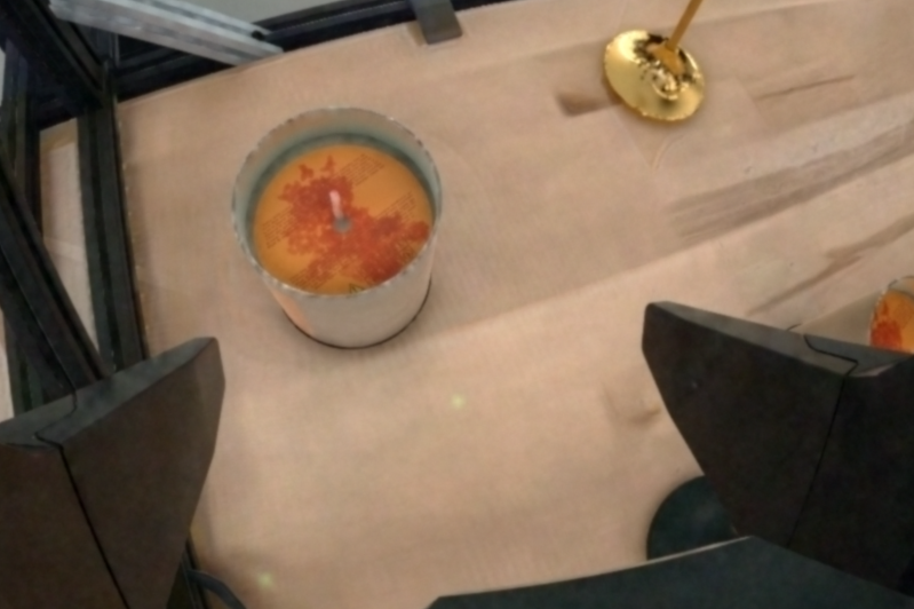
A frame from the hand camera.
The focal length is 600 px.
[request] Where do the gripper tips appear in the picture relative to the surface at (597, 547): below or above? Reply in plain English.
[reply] The gripper tips appear above the surface at (597, 547) in the picture.
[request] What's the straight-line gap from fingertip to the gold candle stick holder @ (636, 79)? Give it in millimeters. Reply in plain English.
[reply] 279 mm, roughly.
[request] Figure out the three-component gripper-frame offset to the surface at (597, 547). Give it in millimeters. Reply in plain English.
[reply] That's 93 mm to the right, 155 mm down and 95 mm forward.
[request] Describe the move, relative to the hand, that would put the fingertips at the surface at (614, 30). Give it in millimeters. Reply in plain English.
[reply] Move the gripper 143 mm to the right, 82 mm up and 269 mm forward.
